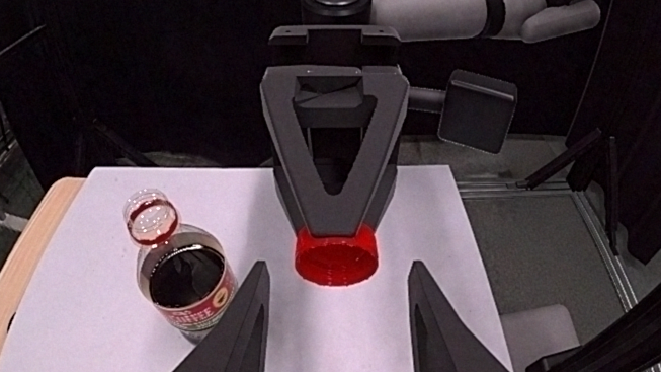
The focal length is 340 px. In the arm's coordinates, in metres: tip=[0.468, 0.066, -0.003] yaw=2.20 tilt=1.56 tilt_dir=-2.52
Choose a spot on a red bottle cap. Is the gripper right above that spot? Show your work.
Red bottle cap: pixel (337, 258)
Spot straight below the gripper: (339, 283)
Error right in the picture ≈ -0.001 m
Error up in the picture ≈ 0.009 m
Picture right, in the arm's axes = (cos(yaw), sin(yaw)) = (cos(2.20), sin(2.20)) = (-0.589, 0.808)
Picture up, in the arm's axes = (-sin(yaw), cos(yaw)) = (-0.808, -0.589)
Move = error right × picture right + error up × picture up = -0.001 × (-0.589, 0.808) + 0.009 × (-0.808, -0.589) = (-0.007, -0.006) m
New position = tip + move = (0.468, 0.066) + (-0.007, -0.006) = (0.461, 0.060) m
Distance to move = √((-0.007)² + (-0.006)²) = 0.009 m
Lined up (within 0.02 m)? 0.009 < 0.02, so yes
